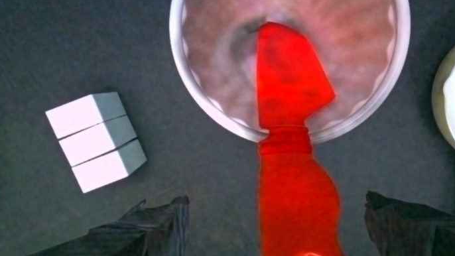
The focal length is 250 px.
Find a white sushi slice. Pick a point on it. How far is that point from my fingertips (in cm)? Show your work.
Where the fingertips would meet: at (274, 204), depth ≈ 8.7 cm
White sushi slice: at (83, 152), depth ≈ 18.5 cm
Ahead = object depth − fingertip depth = 18.5 − 8.7 = 9.8 cm
Right of the fingertips ≈ -13.1 cm
Down from the fingertips ≈ 0.1 cm
Total distance = √(ahead² + right² + down²) = √(9.8² + (-13.1)² + 0.1²) = 16.4 cm
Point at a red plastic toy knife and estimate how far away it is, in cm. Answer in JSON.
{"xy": [286, 188], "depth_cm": 9.1}
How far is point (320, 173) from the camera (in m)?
0.095
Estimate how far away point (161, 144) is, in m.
0.223
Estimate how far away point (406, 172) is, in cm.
22.5
